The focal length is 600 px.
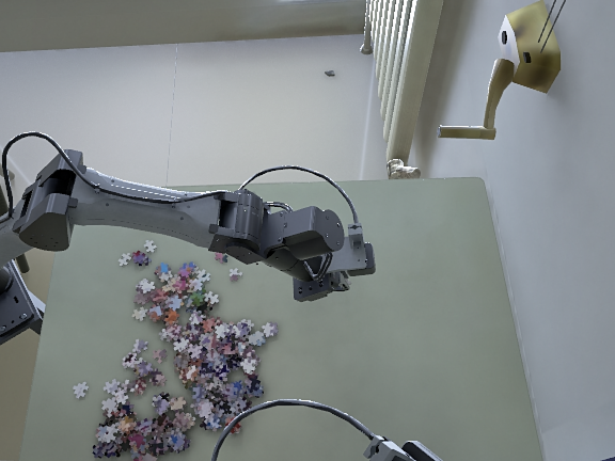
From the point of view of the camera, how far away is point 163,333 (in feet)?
3.273

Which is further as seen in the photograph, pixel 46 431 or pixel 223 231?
pixel 46 431

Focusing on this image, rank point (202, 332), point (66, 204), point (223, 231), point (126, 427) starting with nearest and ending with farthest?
point (66, 204) → point (223, 231) → point (126, 427) → point (202, 332)

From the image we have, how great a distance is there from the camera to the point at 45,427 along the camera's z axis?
940mm

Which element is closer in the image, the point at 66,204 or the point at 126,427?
the point at 66,204

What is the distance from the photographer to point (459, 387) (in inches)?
37.81

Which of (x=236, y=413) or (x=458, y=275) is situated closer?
(x=236, y=413)

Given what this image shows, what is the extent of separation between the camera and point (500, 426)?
93.3cm

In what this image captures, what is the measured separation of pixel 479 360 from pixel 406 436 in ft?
0.573

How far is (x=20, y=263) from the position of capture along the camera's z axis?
1806 mm

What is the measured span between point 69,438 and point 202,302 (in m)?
0.296

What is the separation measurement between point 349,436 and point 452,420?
0.161 meters

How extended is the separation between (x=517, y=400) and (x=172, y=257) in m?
0.623

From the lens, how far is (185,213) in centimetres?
75.1

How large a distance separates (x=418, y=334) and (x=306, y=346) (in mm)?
185

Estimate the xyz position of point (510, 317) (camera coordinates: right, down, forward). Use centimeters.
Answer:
(33.8, 14.5, 101.2)

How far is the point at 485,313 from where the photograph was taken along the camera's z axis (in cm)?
101.6

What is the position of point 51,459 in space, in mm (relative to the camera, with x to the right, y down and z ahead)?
(-398, 356, 918)

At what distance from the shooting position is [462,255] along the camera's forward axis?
41.95 inches

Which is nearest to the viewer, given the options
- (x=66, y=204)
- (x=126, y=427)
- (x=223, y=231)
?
(x=66, y=204)

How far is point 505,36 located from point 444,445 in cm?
60.4

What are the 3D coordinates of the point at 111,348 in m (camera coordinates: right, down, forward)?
(-0.330, 0.199, 0.998)

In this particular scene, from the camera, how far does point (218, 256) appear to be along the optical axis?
3.510 feet
